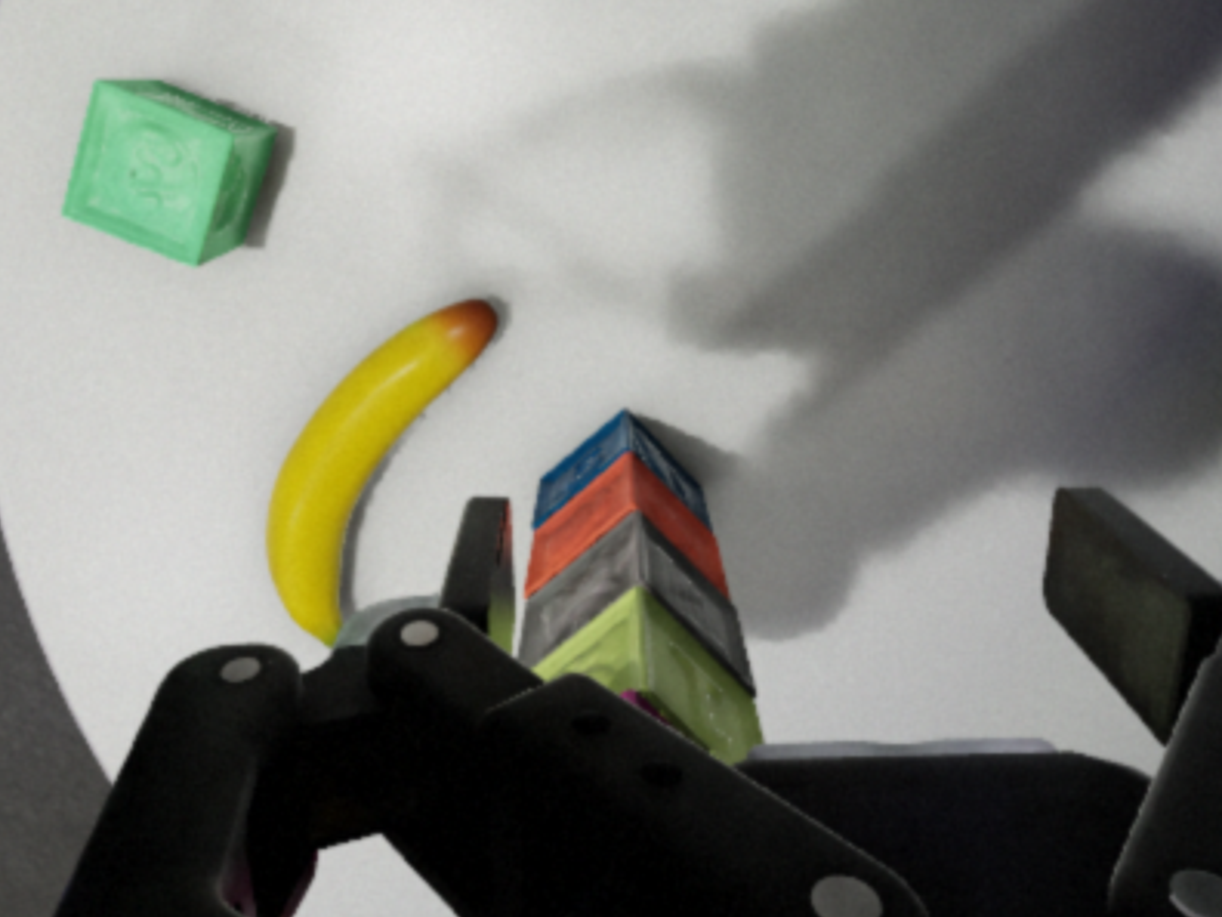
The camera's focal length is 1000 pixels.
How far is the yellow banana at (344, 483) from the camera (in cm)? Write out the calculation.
Actual size ≈ 14.8 cm
Edge pixels: (283, 601), (435, 308)
Size in pixels = √((435 − 283)² + (601 − 308)²) = 330 px
Distance from the camera = focal length × actual size ÷ size in pixels = 1000 × 14.8 ÷ 330 = 44.8 cm
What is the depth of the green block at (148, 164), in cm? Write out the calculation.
Actual size ≈ 7.1 cm
Edge pixels: (80, 142), (255, 200)
Size in pixels = √((255 − 80)² + (200 − 142)²) = 184 px
Distance from the camera = focal length × actual size ÷ size in pixels = 1000 × 7.1 ÷ 184 = 38.6 cm
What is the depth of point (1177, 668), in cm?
12.5
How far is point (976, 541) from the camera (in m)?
0.465
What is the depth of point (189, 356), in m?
0.447
